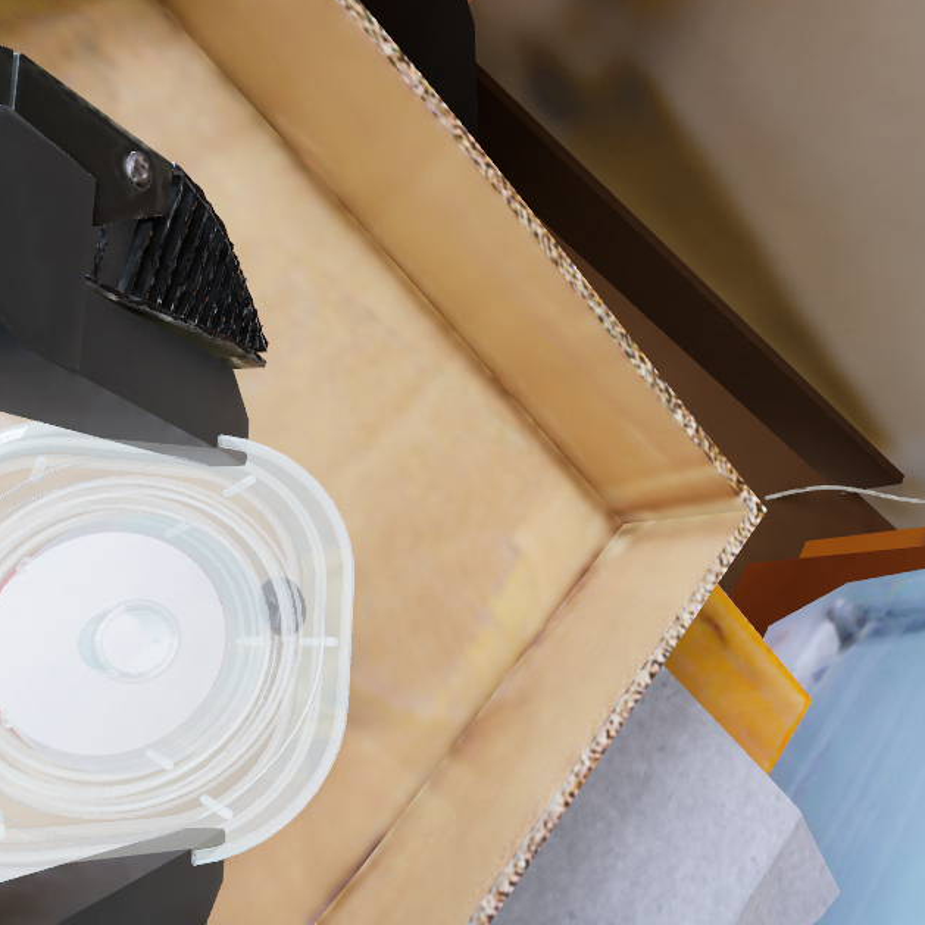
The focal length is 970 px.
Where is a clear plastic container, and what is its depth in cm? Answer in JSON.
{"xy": [162, 711], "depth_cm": 15.8}
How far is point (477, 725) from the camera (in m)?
0.265
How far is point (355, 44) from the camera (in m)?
0.226
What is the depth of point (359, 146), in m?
0.252
